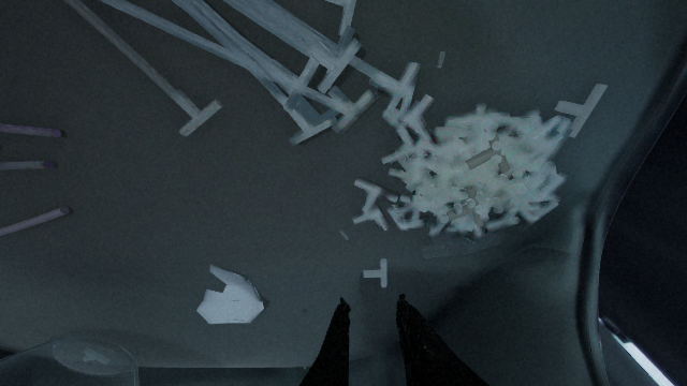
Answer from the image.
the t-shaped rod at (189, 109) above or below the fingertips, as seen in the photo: above
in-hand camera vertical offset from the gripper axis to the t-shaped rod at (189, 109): 8 centimetres up
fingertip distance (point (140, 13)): 13 centimetres
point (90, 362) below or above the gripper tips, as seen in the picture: below
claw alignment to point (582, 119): 7 centimetres right, 8 centimetres up
